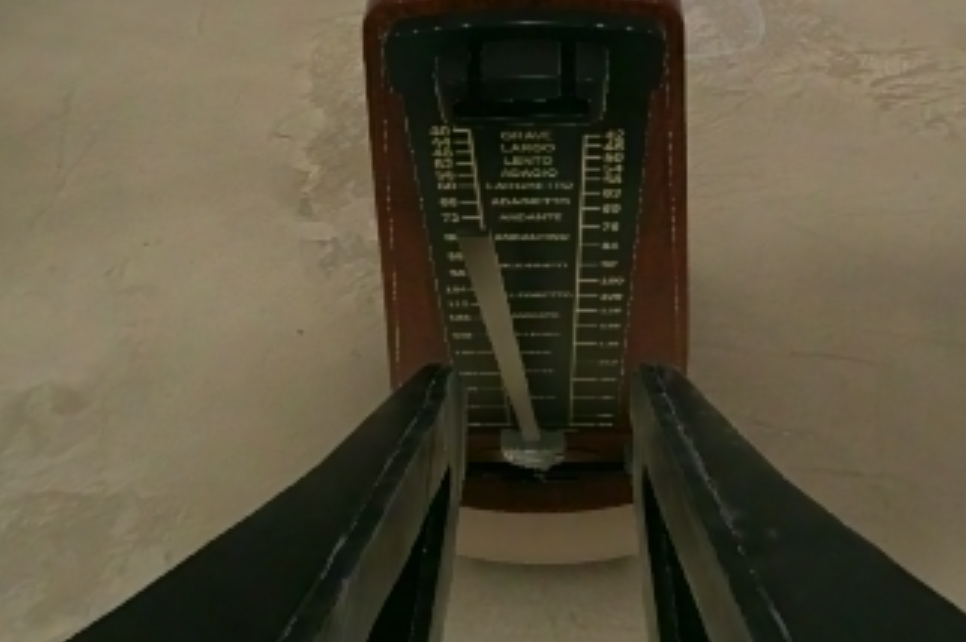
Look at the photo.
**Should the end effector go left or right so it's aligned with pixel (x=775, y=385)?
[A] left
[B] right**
[B]

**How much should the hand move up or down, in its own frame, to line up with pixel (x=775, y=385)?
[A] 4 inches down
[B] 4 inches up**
[A]

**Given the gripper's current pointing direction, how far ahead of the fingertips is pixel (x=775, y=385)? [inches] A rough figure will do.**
5 inches.

